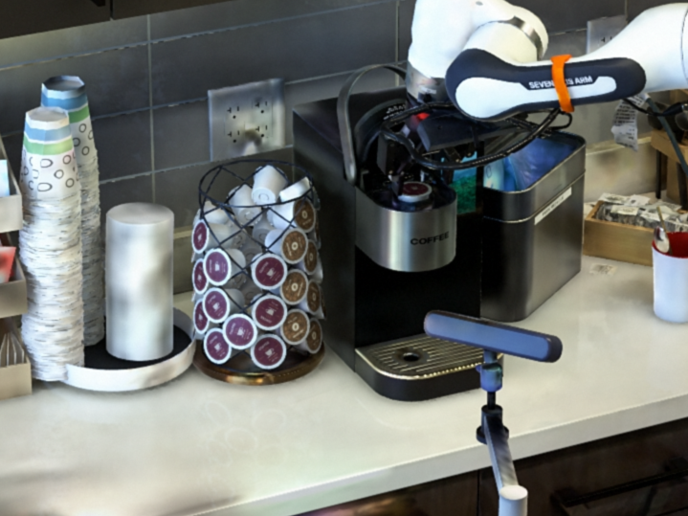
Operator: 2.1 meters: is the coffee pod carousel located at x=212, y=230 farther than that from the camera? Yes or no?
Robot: Yes
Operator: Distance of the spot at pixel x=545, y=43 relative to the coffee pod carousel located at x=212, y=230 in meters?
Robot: Around 0.58 meters
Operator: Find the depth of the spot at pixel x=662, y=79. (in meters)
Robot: Around 3.71 meters
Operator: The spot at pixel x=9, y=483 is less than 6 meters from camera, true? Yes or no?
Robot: Yes
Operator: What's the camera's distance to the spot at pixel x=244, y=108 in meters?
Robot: Around 4.36 meters
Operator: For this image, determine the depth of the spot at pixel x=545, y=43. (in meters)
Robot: Around 3.84 meters
